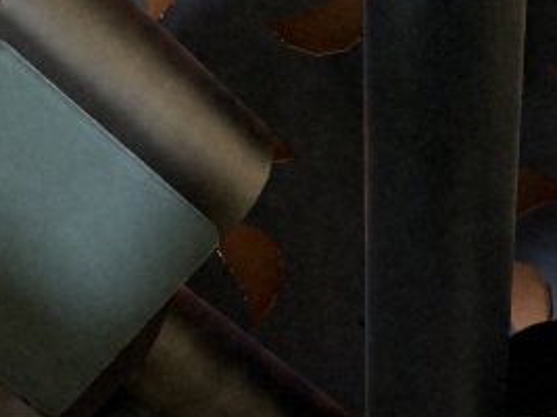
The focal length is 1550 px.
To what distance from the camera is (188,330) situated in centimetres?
12.4

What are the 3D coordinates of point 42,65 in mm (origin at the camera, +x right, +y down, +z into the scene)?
(-16, -9, 103)

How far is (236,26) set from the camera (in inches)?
7.44

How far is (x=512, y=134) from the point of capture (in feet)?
0.39

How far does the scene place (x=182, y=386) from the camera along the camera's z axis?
0.12m

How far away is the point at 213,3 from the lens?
188mm

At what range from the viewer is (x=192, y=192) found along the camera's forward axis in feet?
0.36

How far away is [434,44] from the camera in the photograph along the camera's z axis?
0.11m

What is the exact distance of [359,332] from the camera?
0.654ft

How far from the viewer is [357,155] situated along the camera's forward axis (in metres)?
0.19

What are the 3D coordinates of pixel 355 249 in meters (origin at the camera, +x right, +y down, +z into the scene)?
(0.010, 0.005, 0.197)

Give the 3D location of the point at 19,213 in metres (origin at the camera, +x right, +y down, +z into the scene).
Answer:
(-0.017, 0.000, 0.103)
